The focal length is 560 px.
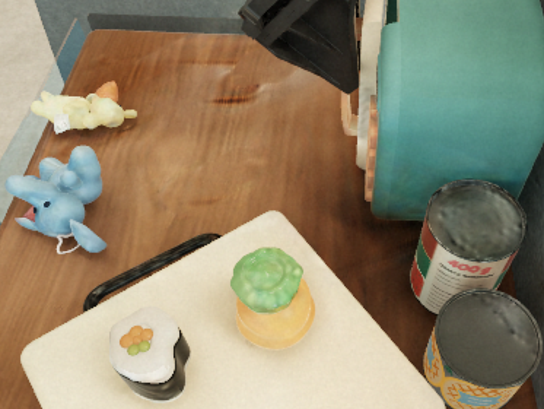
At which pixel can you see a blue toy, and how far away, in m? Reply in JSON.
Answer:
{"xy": [61, 197], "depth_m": 0.433}

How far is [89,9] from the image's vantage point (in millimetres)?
622

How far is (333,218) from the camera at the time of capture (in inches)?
17.36

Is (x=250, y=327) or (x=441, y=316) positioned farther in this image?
(x=441, y=316)

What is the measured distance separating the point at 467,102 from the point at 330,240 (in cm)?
15.5

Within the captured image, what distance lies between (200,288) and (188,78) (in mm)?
304

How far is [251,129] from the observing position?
0.506 metres

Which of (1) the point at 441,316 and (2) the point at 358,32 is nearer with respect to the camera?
(1) the point at 441,316

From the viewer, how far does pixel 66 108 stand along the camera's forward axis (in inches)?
19.42

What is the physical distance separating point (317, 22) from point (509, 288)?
23.1 centimetres

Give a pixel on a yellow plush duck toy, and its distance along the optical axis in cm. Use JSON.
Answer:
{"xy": [69, 116], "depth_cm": 49.9}

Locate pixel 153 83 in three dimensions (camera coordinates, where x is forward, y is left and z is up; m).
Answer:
(0.550, 0.107, 0.111)

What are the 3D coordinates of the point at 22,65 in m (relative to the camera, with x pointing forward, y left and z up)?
(1.628, 0.653, 0.368)

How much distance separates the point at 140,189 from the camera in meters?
0.473

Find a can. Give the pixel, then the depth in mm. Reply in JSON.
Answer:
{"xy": [479, 365], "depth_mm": 307}

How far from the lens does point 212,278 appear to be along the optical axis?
0.987ft

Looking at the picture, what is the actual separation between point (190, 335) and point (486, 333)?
0.562 feet

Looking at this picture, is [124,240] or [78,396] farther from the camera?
[124,240]

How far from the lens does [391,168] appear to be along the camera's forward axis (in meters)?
0.365

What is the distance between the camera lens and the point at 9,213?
18.42 inches
